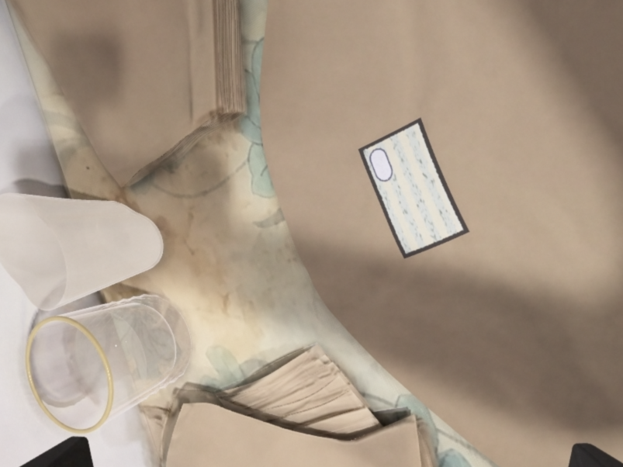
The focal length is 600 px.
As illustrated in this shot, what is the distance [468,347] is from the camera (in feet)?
1.291

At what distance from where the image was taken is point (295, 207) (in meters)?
0.439

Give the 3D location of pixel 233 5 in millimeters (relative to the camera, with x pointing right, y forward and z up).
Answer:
(-55, 429, 161)

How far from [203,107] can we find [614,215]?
27.5cm

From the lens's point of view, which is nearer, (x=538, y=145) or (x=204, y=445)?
(x=538, y=145)

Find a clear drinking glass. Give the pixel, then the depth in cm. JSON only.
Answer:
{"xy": [140, 361], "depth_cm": 44.4}

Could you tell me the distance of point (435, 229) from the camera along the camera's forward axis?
0.392 meters

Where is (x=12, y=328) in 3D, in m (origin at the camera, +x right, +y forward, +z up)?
(-0.236, 0.469, -0.075)

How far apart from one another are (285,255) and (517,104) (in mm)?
193

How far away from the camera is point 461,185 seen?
38.0 centimetres

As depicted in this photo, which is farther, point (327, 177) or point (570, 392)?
point (327, 177)

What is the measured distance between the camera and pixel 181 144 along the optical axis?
0.469 meters

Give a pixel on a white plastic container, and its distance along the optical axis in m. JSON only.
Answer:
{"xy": [115, 242], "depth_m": 0.449}

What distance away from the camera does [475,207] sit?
37.8cm

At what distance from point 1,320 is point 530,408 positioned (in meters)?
0.393

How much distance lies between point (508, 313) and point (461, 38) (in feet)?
0.569

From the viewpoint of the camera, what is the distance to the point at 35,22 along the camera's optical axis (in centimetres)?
50.3

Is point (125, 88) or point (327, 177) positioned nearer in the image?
point (327, 177)

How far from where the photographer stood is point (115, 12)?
0.449 m
